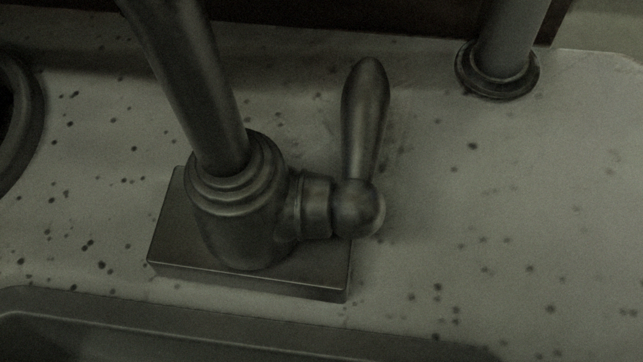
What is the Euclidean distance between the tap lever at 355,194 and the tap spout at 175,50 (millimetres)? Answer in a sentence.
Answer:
A straight line from the tap lever at 355,194 to the tap spout at 175,50 would be 97 mm long.
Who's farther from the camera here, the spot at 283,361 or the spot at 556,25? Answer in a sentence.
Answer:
Looking at the spot at 283,361 and the spot at 556,25, the one further back is the spot at 556,25.
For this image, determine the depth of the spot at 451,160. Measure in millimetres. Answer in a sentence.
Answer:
From the lens, the spot at 451,160 is about 273 mm away.
